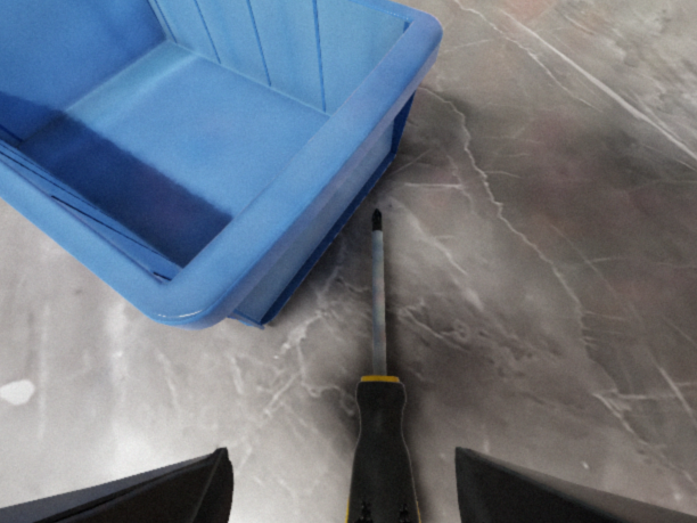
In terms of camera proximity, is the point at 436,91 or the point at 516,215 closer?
the point at 516,215

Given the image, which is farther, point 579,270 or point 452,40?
point 452,40

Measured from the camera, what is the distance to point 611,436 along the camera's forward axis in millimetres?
102

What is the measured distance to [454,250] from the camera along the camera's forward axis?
0.429 ft

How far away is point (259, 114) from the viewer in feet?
0.528

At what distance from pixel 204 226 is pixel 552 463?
169mm

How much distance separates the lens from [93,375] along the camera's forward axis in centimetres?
11.5

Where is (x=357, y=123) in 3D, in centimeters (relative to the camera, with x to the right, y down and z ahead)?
(0.3, -4.0, 8.0)

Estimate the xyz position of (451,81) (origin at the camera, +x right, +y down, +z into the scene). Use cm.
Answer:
(6.5, -11.3, 17.3)

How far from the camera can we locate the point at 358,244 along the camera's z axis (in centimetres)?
13.3

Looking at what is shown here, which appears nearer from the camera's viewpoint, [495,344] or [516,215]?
[495,344]

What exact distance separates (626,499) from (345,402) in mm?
86

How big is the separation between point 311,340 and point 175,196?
99mm

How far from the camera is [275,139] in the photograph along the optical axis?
0.153 metres

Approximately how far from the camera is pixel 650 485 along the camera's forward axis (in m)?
0.096

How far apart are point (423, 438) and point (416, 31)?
144 millimetres

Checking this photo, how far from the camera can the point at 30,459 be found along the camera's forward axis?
0.343 ft
